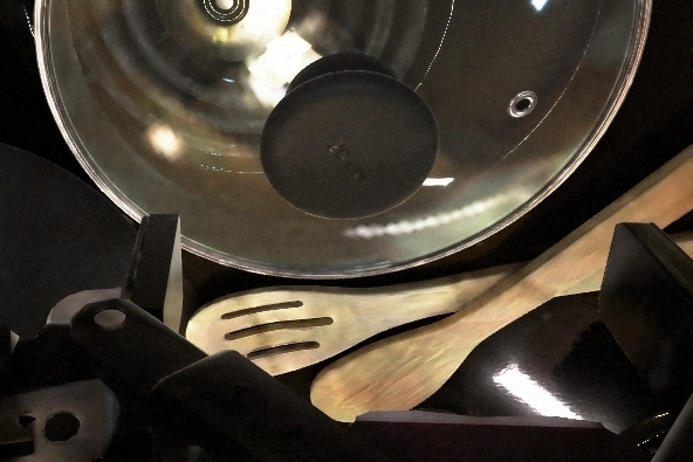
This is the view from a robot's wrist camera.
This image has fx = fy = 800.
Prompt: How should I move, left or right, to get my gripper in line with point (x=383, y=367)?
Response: Pretty sure it's right.

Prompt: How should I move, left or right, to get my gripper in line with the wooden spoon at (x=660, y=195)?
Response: Pretty sure it's right.

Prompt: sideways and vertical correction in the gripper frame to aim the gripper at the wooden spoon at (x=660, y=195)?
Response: It's 13.7 centimeters to the right and 5.0 centimeters down.

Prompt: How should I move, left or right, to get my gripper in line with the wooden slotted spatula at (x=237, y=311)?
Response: Pretty sure it's left.

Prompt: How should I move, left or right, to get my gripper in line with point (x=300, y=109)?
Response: Pretty sure it's left.

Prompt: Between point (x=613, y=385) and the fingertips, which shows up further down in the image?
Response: In the image, point (x=613, y=385) appears further down.

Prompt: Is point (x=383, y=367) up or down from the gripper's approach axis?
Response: In gripper coordinates, pointing straight at point (x=383, y=367) requires the gripper to move down.

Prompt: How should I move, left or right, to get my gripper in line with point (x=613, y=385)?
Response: Pretty sure it's right.

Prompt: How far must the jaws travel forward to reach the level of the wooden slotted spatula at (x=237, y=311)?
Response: 19.7 centimeters in the pointing direction.

